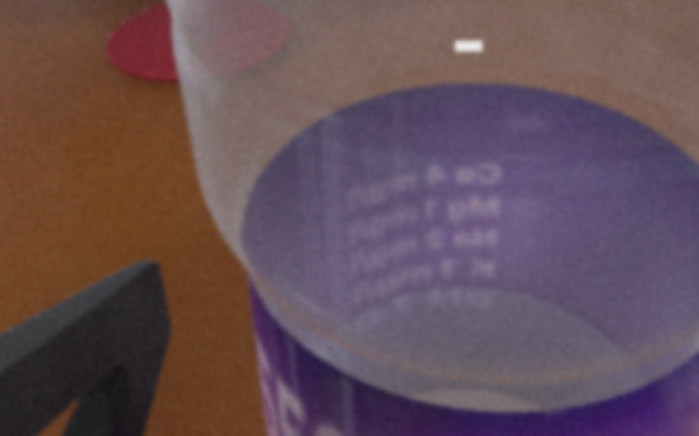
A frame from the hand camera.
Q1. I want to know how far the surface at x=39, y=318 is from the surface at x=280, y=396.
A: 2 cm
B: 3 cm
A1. B

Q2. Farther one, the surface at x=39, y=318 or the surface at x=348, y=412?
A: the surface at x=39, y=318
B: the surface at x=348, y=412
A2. A

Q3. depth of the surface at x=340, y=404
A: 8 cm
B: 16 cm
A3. A

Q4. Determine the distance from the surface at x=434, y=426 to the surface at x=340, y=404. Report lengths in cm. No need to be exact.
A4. 1 cm.

